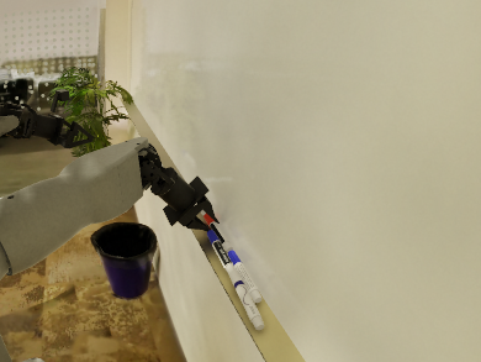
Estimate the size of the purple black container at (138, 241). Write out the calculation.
Real size ≈ 37.7 cm
Edge pixels: (116, 222), (146, 291)
Size in pixels = √((146 - 116)² + (291 - 222)²) = 75 px
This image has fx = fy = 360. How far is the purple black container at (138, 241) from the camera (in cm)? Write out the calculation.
Distance = focal length · real size / size in pixels = 360 · 37.7 / 75 = 181.0 cm
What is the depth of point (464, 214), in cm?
23.4
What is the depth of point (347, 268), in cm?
38.6
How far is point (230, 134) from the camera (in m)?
0.683
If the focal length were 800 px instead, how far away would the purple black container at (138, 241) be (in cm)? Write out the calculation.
Distance = focal length · real size / size in pixels = 800 · 37.7 / 75 = 402.1 cm
